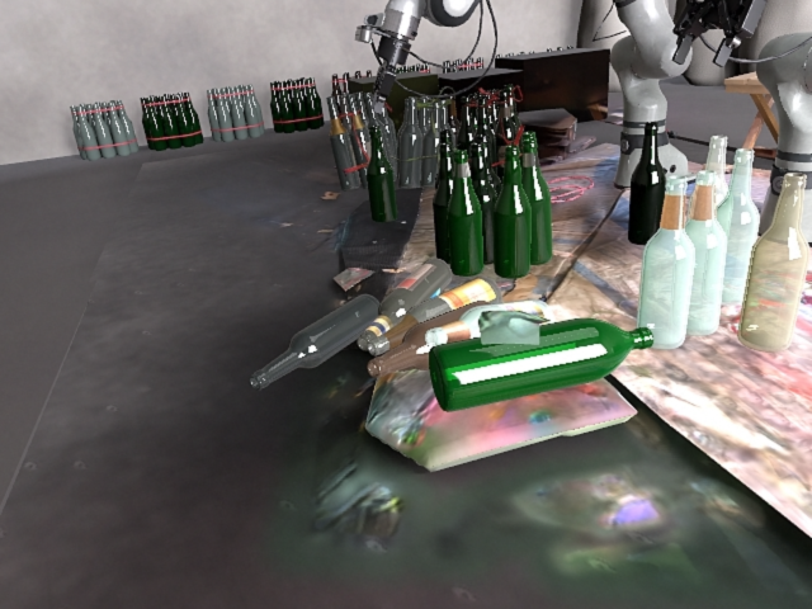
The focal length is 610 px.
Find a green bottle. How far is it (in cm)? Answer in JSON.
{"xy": [475, 378], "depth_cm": 76.4}
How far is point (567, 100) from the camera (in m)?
2.703
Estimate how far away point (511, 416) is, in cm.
78.5
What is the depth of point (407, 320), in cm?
99.2
